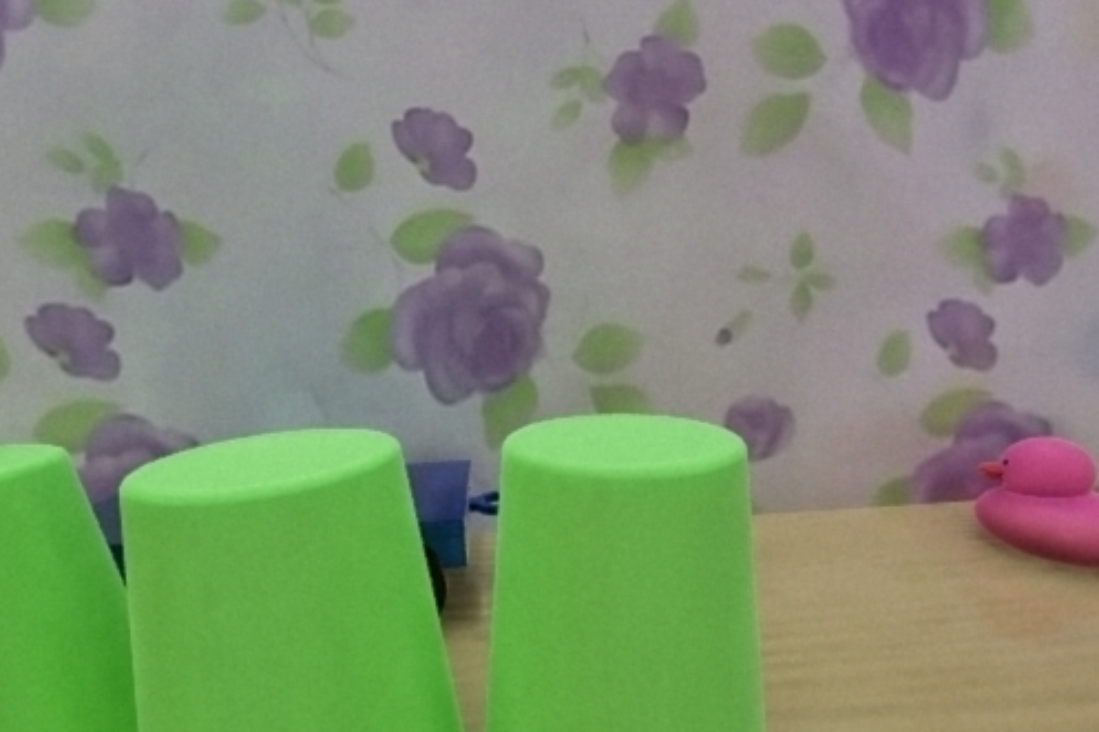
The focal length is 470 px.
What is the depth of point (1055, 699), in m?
0.128
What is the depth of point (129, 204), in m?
0.222
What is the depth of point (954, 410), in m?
0.258
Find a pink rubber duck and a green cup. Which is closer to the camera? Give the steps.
Pink rubber duck: at (1089, 529), depth ~ 18.4 cm
Green cup: at (613, 598), depth ~ 6.8 cm
Compare the depths: 6.8 < 18.4
Closer: green cup
